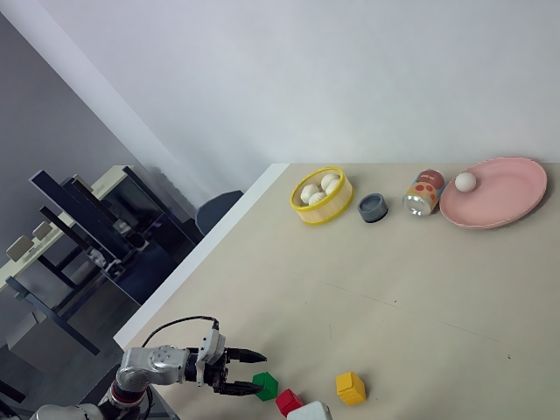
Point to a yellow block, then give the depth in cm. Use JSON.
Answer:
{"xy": [349, 392], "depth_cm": 68.3}

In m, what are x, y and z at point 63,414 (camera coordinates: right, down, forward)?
(-0.346, 0.327, 0.693)

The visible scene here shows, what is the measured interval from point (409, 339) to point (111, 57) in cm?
169.8

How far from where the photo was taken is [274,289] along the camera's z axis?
1.047 meters

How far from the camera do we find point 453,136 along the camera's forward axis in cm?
95.1

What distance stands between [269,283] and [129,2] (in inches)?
40.49

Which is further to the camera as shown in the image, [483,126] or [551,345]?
[483,126]

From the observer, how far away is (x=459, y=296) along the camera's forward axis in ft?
2.423

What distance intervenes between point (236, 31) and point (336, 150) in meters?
0.435

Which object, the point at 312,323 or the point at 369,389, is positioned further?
the point at 312,323

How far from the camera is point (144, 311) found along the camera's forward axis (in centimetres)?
133.6

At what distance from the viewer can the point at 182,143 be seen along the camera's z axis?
2089 millimetres

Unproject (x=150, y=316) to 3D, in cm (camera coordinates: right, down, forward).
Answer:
(-38.5, 31.7, 129.4)

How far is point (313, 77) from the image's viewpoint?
1104 millimetres

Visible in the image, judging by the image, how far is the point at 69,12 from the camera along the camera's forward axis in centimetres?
178.1

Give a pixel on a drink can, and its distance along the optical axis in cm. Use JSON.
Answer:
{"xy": [414, 198], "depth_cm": 90.2}

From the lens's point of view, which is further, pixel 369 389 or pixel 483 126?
pixel 483 126

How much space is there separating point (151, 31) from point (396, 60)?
92.4cm

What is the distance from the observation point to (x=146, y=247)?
2.400 metres

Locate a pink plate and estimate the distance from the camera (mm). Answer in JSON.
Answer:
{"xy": [502, 194], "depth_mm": 846}
